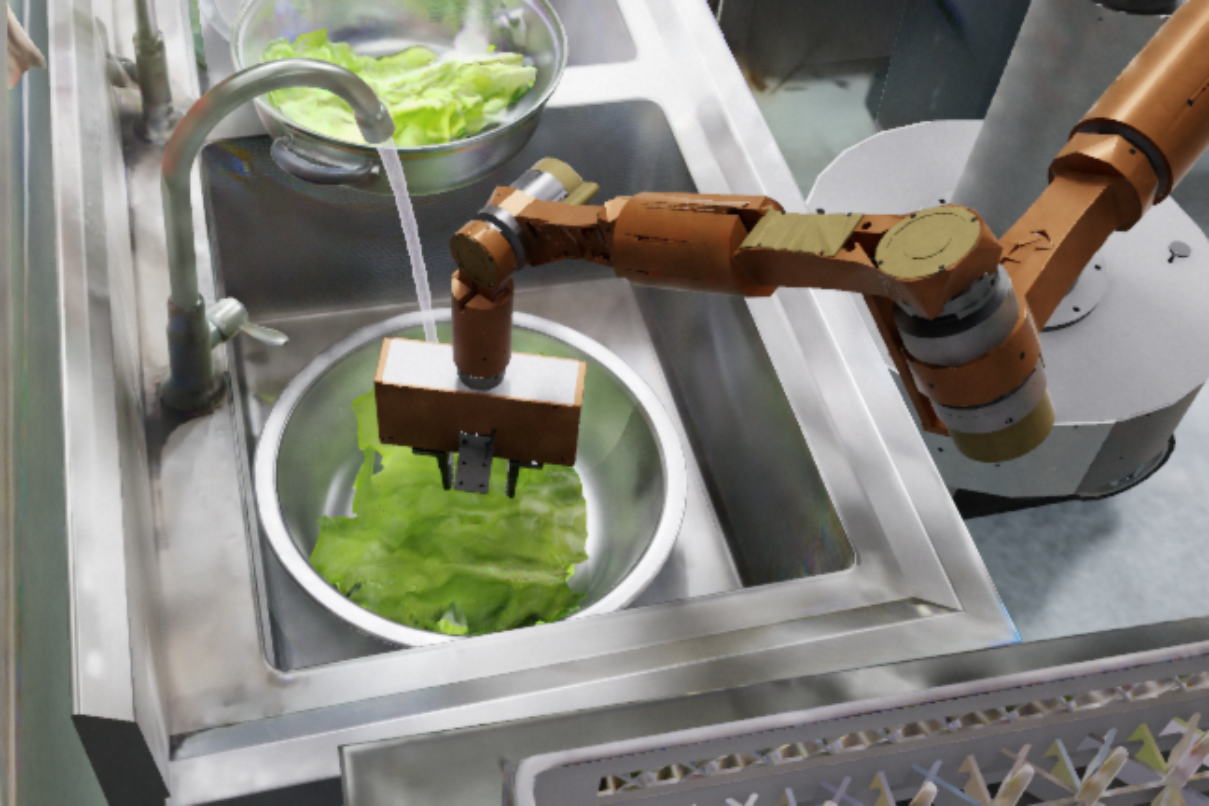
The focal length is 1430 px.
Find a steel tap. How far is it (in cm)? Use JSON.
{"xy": [187, 355], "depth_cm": 98.3}
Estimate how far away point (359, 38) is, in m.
1.292
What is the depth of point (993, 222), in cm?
166.5
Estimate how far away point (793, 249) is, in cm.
78.7
